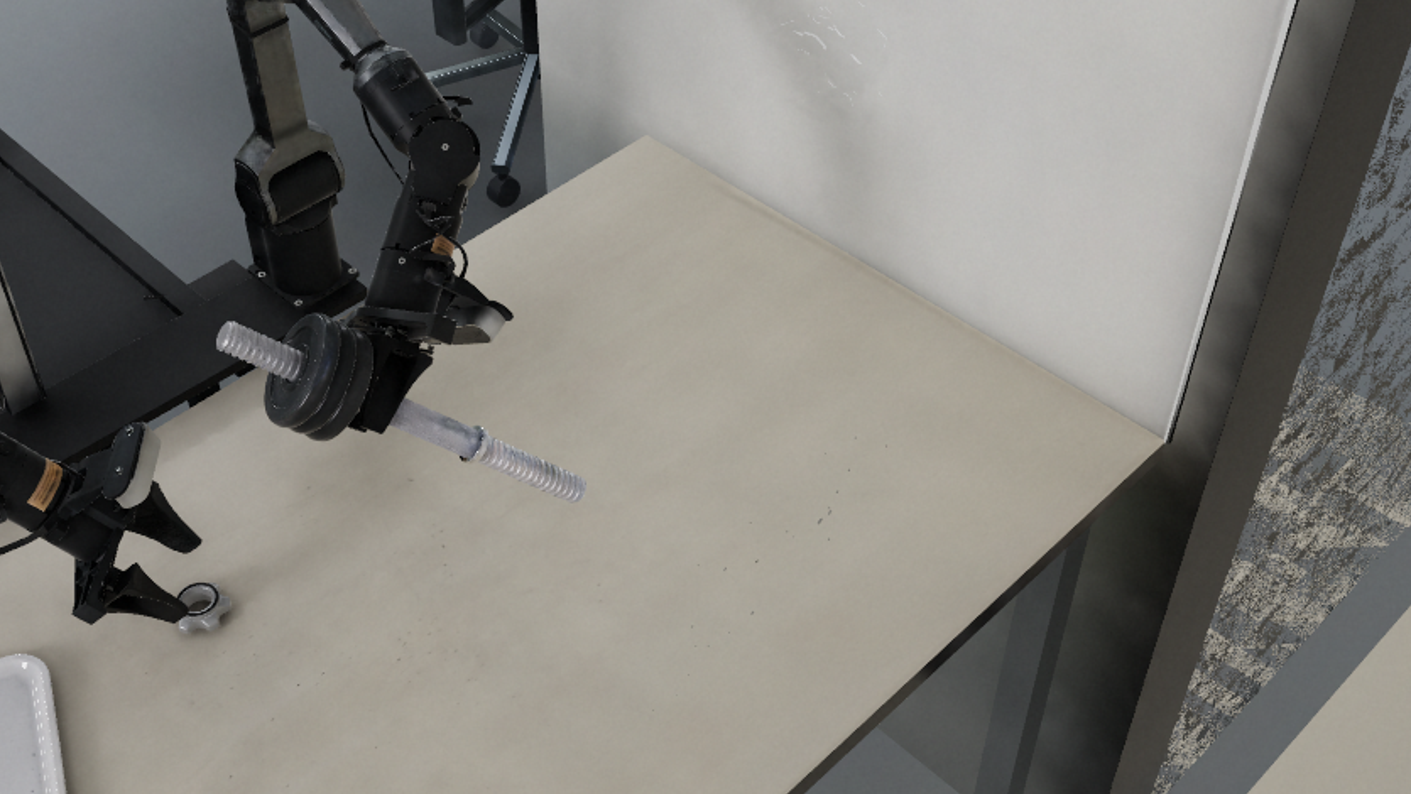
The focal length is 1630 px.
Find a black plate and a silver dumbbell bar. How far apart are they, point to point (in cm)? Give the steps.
Black plate: at (294, 399), depth ~ 124.9 cm
Silver dumbbell bar: at (472, 445), depth ~ 133.9 cm
Difference in the image plane ~ 13.9 cm
Depth difference = 133.9 - 124.9 = 9.0 cm
Straight-line distance = sqrt(difference in the image plane**2 + depth difference**2) = sqrt(13.9**2 + 9.0**2) = 16.6 cm
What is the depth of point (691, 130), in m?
1.860
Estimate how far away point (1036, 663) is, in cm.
169.9
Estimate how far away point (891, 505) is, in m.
1.472
